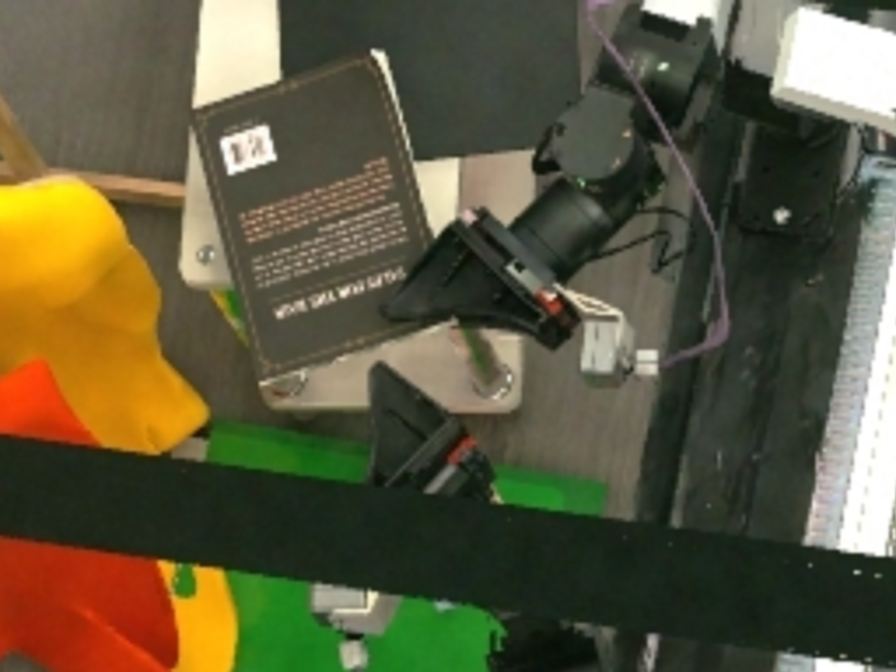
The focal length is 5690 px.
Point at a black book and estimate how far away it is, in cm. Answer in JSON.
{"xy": [299, 281], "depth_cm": 399.6}
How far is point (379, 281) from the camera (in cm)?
397.7
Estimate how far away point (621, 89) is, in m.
3.943
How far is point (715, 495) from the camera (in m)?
4.324
